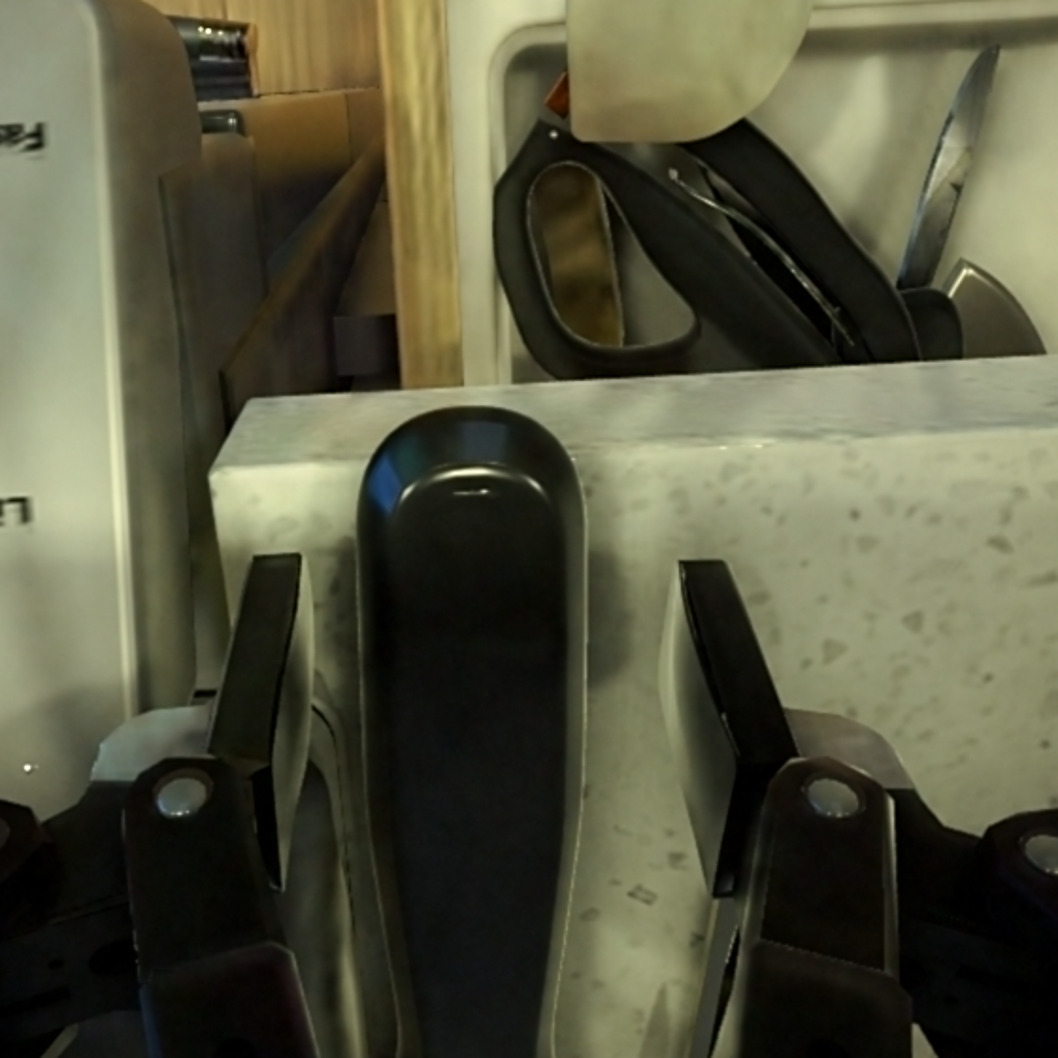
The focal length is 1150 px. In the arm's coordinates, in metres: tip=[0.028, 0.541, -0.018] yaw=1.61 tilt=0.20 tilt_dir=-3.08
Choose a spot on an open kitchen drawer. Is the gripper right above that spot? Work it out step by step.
Open kitchen drawer: at (419, 212)
Where the gripper would land: (482, 571)
Gap right in the picture ≈ -0.009 m
Gap up in the picture ≈ 0.041 m
Picture right, in the arm's axes = (cos(yaw), sin(yaw)) = (cos(1.61), sin(1.61)) = (-0.039, 0.999)
Picture up, in the arm's axes = (-sin(yaw), cos(yaw)) = (-0.999, -0.039)
Move = gap right × picture right + gap up × picture up = -0.009 × (-0.039, 0.999) + 0.041 × (-0.999, -0.039) = (-0.041, -0.011) m
New position = tip + move = (0.028, 0.541) + (-0.041, -0.011) = (-0.013, 0.530) m
Distance to move = √((-0.041)² + (-0.011)²) = 0.042 m
Lined up (within 0.02 m)? 0.042 ≥ 0.02, so no
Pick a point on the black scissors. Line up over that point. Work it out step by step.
Black scissors: at (743, 321)
Where the gripper would land: (482, 571)
Gap right in the picture ≈ 0.064 m
Gap up in the picture ≈ 0.013 m
Picture right, in the arm's axes = (cos(yaw), sin(yaw)) = (cos(1.61), sin(1.61)) = (-0.039, 0.999)
Picture up, in the arm's axes = (-sin(yaw), cos(yaw)) = (-0.999, -0.039)
Move = gap right × picture right + gap up × picture up = 0.064 × (-0.039, 0.999) + 0.013 × (-0.999, -0.039) = (-0.015, 0.063) m
New position = tip + move = (0.028, 0.541) + (-0.015, 0.063) = (0.013, 0.604) m
Distance to move = √((-0.015)² + 0.063²) = 0.065 m
Lined up before moving (within 0.02 m)? 0.065 ≥ 0.02, so no
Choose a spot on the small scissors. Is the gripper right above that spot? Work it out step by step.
Small scissors: at (945, 191)
Where the gripper would land: (482, 571)
Gap right in the picture ≈ 0.116 m
Gap up in the picture ≈ 0.038 m
Picture right, in the arm's axes = (cos(yaw), sin(yaw)) = (cos(1.61), sin(1.61)) = (-0.039, 0.999)
Picture up, in the arm's axes = (-sin(yaw), cos(yaw)) = (-0.999, -0.039)
Move = gap right × picture right + gap up × picture up = 0.116 × (-0.039, 0.999) + 0.038 × (-0.999, -0.039) = (-0.042, 0.114) m
New position = tip + move = (0.028, 0.541) + (-0.042, 0.114) = (-0.014, 0.655) m
Distance to move = √((-0.042)² + 0.114²) = 0.121 m
Lined up (within 0.02 m)? 0.121 ≥ 0.02, so no
